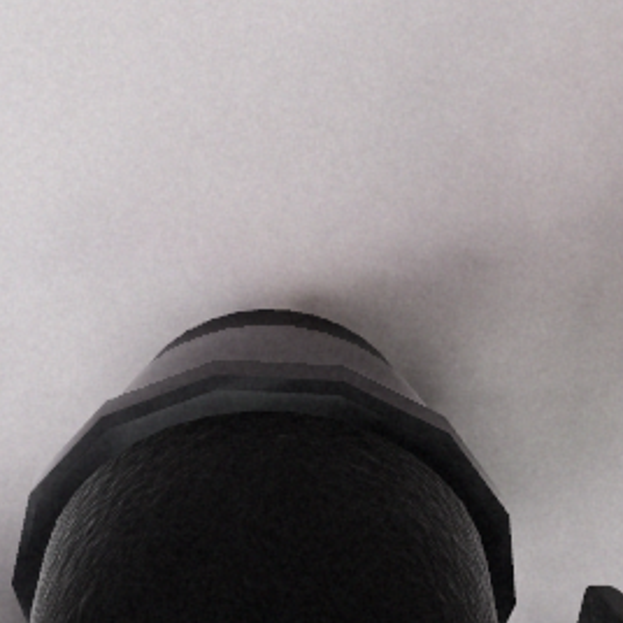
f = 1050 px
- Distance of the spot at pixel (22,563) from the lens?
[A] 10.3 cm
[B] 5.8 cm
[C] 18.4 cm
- A
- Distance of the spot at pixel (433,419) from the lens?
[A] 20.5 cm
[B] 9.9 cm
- B
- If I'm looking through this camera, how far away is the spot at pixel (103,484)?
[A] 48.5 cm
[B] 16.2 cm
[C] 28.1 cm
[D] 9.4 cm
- D
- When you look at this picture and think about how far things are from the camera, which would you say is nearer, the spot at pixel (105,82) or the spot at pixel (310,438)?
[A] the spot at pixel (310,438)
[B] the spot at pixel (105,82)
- A
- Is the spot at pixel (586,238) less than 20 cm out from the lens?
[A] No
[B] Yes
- B
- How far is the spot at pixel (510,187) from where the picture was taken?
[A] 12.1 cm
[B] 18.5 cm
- A
